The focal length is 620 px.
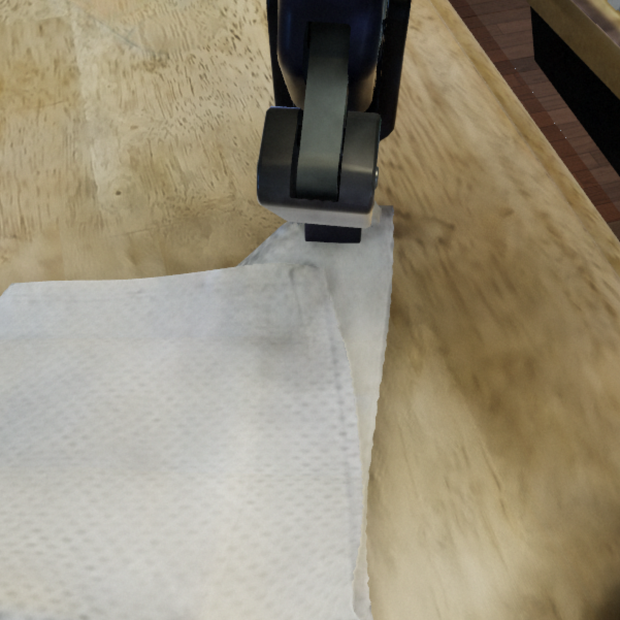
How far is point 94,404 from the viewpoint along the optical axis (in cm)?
21.7

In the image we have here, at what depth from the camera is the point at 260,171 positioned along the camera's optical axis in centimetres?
13.9

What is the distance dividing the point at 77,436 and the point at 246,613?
8.1cm

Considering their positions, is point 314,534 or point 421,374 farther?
point 421,374

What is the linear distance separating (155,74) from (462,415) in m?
0.255

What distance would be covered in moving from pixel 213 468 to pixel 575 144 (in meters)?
1.676

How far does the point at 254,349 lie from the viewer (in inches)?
8.98

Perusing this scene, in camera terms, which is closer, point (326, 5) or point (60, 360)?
point (326, 5)

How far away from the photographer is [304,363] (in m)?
0.223

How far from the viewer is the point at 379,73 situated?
0.192 metres

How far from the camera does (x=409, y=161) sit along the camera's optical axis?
0.319m

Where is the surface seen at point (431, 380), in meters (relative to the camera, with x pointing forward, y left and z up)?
(0.252, -0.049, -0.029)

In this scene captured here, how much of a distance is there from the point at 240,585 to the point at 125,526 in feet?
0.132

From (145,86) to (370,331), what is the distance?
21.0 centimetres

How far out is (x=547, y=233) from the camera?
29.3 cm

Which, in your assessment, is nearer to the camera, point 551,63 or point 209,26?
point 209,26

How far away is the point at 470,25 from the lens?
6.293 feet

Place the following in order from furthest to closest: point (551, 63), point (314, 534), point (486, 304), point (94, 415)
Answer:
1. point (551, 63)
2. point (486, 304)
3. point (94, 415)
4. point (314, 534)

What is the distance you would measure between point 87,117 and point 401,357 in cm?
21.5

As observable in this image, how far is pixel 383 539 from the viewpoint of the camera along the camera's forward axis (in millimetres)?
218

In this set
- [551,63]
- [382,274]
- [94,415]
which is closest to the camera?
[94,415]

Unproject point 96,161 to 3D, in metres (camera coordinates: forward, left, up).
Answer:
(0.318, 0.108, 0.075)

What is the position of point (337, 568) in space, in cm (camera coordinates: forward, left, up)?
(18.7, -0.9, -7.9)
